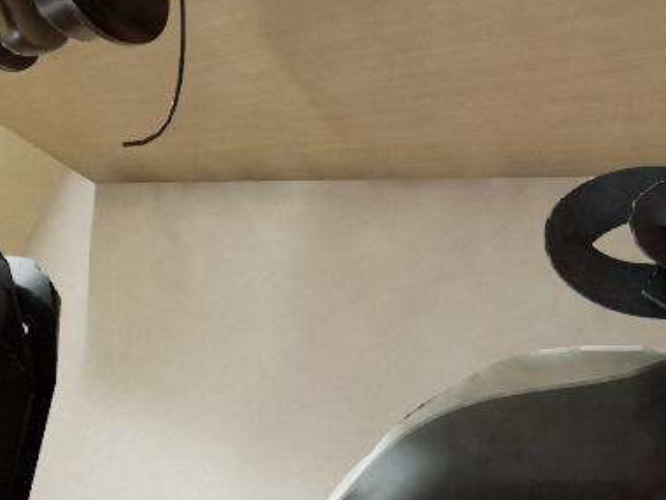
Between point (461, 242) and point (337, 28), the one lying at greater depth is point (461, 242).
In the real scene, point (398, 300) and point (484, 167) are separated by 260 mm, point to point.
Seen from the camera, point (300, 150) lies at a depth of 803 mm.
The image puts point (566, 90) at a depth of 515 mm.
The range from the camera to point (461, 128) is 626 mm.
